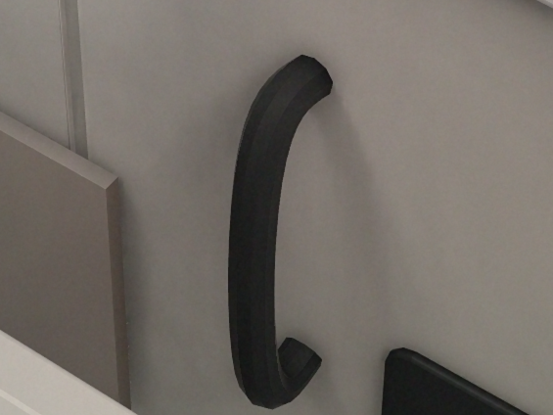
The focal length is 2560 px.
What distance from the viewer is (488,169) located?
0.441 metres

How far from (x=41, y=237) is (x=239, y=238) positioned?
0.300 feet

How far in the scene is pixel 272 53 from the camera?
1.499ft

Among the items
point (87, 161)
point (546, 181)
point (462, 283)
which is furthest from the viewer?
point (87, 161)

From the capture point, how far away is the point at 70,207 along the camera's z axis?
525 millimetres

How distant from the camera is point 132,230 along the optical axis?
1.723 feet

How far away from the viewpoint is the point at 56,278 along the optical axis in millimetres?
548

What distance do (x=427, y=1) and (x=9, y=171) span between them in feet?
0.454

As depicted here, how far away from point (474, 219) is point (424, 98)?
27 mm

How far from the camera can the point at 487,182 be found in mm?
443

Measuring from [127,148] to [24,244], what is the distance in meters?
0.051

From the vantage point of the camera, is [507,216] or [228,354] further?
[228,354]

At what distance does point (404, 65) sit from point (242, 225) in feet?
0.146

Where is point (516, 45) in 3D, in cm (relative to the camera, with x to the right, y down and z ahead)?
(3.9, -2.6, 41.5)

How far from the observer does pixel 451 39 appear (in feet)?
1.392

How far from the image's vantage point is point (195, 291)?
526 millimetres

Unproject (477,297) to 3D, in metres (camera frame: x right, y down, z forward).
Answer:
(0.037, 0.016, 0.467)

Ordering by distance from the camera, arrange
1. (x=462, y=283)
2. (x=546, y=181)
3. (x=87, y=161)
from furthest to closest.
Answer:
(x=87, y=161), (x=462, y=283), (x=546, y=181)

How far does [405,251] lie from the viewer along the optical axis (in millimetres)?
471

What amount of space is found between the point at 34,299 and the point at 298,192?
10.1 cm

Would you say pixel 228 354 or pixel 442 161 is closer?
pixel 442 161

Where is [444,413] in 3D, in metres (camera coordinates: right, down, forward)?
(0.032, 0.040, 0.494)

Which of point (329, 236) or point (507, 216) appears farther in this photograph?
point (329, 236)
